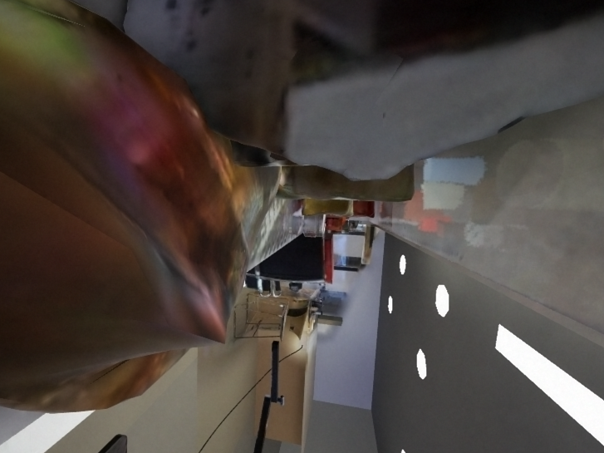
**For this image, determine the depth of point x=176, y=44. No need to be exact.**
about 3 in

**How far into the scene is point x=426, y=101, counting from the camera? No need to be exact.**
about 2 in

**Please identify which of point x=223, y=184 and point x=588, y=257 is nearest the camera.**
point x=223, y=184

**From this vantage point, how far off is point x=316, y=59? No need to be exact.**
about 2 in

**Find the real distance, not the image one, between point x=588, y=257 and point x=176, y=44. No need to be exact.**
about 8 in

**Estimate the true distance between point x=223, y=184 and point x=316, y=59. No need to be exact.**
about 2 in

